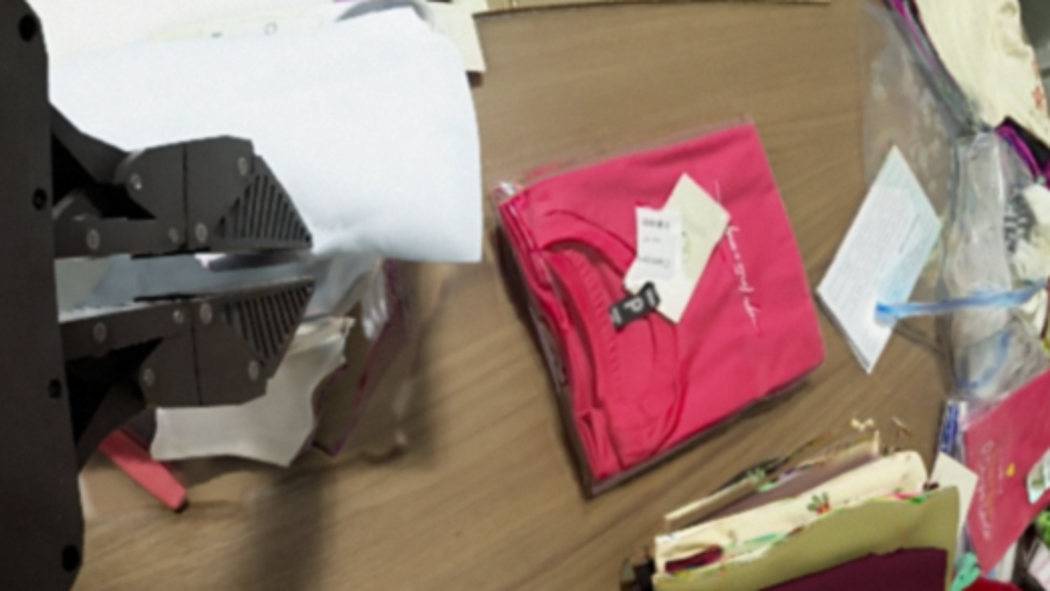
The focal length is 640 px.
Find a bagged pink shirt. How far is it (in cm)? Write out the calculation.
Pixel: (692, 293)
Opposite edges: (615, 149), (715, 427)
Size in pixels = √((715 − 615)² + (427 − 149)²) = 295 px
Physical size ≈ 19.7 cm
Depth = focal length × physical size / size in pixels = 640 × 19.7 / 295 = 42.7 cm
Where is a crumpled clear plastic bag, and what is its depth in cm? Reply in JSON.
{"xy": [913, 99], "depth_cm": 52.1}
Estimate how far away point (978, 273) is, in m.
0.513
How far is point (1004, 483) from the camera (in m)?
0.569
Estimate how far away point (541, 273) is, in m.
0.374
